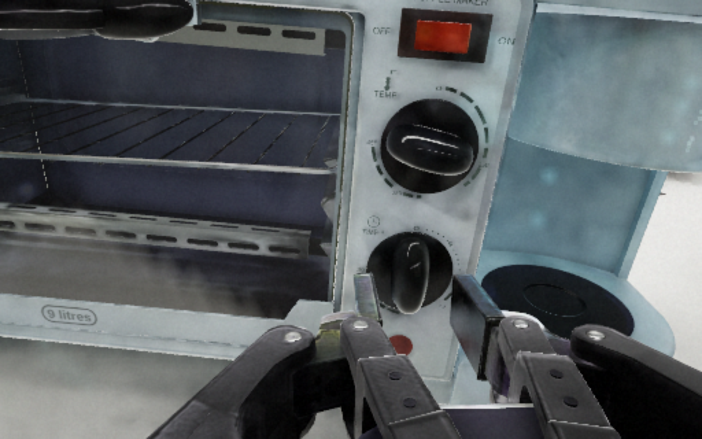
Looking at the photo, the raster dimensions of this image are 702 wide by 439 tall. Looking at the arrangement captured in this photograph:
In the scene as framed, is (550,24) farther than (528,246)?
No

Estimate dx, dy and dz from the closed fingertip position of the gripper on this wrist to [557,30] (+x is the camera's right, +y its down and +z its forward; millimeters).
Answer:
(60, -105, 9)

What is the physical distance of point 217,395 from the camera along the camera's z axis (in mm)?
93

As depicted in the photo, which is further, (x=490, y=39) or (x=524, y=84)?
(x=524, y=84)

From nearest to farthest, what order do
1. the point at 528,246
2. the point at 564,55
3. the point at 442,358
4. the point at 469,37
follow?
1. the point at 469,37
2. the point at 564,55
3. the point at 442,358
4. the point at 528,246

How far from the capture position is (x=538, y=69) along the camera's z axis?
0.190m

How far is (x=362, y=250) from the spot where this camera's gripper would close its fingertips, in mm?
30

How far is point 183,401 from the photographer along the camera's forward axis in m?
0.228

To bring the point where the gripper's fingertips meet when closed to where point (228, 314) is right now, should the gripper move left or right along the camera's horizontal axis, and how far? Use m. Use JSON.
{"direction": "left", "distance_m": 0.079}

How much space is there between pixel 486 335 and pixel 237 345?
0.125 metres

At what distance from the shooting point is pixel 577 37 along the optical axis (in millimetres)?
174

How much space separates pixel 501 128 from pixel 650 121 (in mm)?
58

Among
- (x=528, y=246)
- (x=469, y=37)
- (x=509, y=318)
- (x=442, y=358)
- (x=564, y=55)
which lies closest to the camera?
(x=509, y=318)

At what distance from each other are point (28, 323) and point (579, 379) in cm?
23.4

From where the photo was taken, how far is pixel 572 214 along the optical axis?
305 millimetres

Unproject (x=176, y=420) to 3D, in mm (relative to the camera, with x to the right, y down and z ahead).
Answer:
(-33, 38, 86)

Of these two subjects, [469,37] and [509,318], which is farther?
[469,37]

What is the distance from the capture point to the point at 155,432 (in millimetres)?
82

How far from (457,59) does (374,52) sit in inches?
1.13

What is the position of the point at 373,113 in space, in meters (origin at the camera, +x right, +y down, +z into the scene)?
(0.008, -0.039, 0.166)

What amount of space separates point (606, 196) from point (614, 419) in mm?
214

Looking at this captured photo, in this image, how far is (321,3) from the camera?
0.152 meters

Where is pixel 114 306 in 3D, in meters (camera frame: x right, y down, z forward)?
(-0.109, 0.040, 0.206)

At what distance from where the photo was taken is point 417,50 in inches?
6.07

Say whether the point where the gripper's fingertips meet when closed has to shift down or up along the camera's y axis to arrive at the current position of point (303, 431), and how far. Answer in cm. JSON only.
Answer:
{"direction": "down", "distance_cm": 2.4}

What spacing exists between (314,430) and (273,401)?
0.430ft

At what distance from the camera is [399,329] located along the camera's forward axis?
0.204 m
